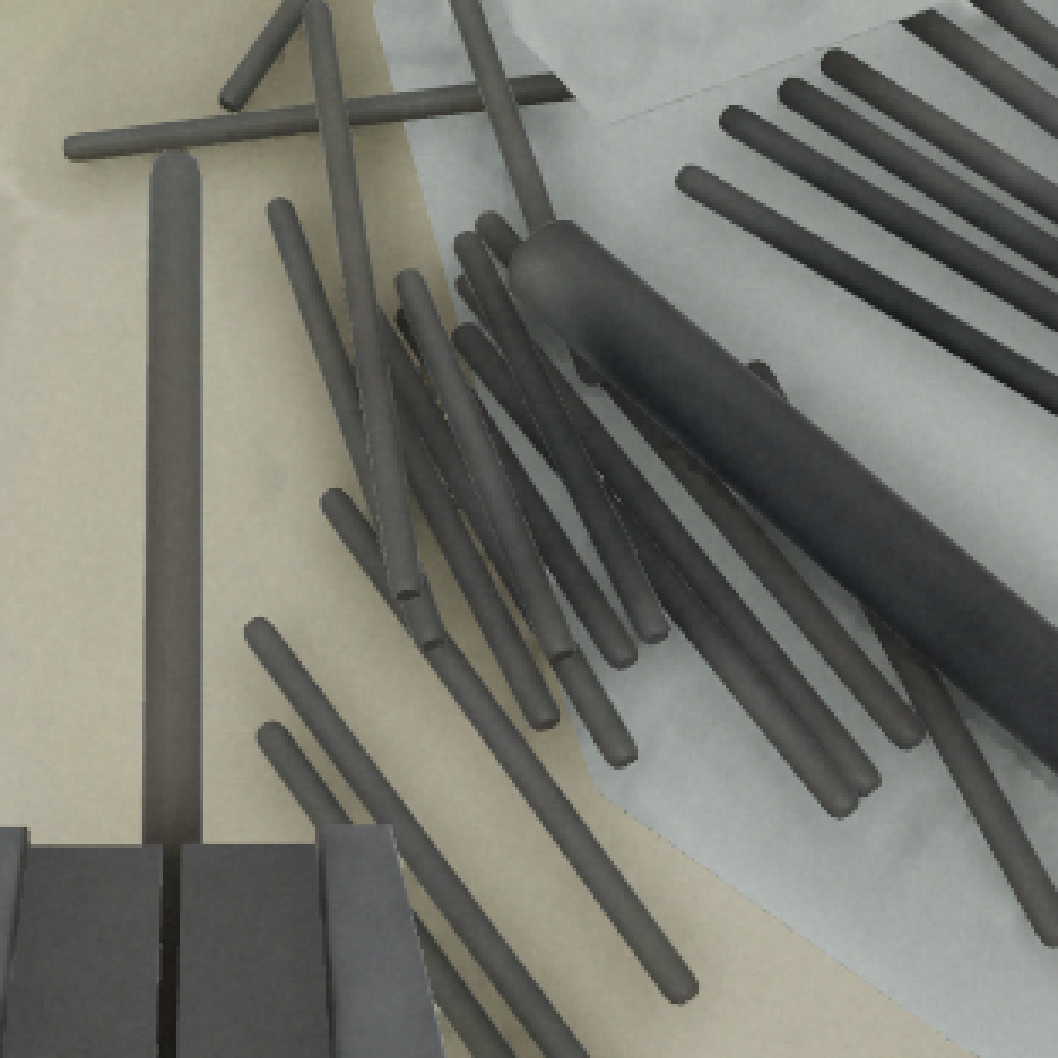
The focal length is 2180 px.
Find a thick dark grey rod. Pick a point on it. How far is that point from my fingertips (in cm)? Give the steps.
Where the fingertips would meet: at (172, 1003), depth ≈ 12.4 cm
Thick dark grey rod: at (1019, 659), depth ≈ 21.1 cm
Ahead = object depth - fingertip depth = 21.1 - 12.4 = 8.7 cm
Right of the fingertips ≈ 8.0 cm
Down from the fingertips ≈ -1.0 cm
Straight-line distance = √(ahead² + right² + down²) = √(8.7² + 8.0² + (-1.0)²) = 11.9 cm
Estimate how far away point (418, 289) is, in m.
0.26
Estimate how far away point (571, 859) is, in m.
0.23
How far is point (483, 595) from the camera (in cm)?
24.1
